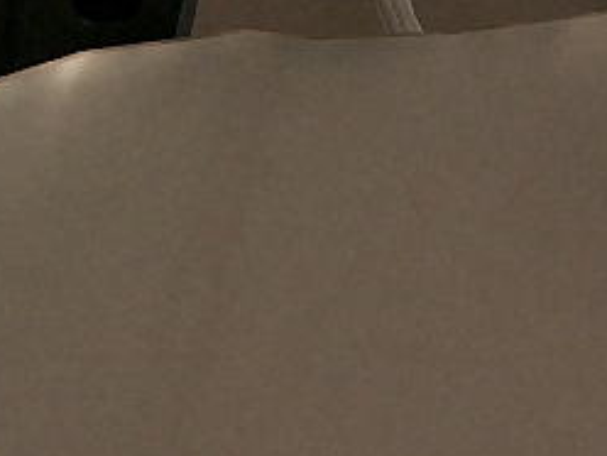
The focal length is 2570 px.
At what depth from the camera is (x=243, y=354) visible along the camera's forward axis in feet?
0.774

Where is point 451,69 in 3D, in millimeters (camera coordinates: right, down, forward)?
(13, -14, 233)

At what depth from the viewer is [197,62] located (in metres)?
0.216

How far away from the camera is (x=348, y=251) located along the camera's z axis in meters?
0.237

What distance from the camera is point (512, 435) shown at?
10.55 inches

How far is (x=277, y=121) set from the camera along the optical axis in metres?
0.224

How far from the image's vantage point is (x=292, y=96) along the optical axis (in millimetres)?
223

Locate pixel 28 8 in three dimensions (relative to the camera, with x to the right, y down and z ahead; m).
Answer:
(-0.025, -0.020, 0.230)

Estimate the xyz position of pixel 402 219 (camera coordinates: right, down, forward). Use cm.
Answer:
(0.9, -0.1, 23.9)

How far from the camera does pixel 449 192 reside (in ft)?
0.794

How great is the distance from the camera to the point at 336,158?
0.230 metres

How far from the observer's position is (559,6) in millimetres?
463
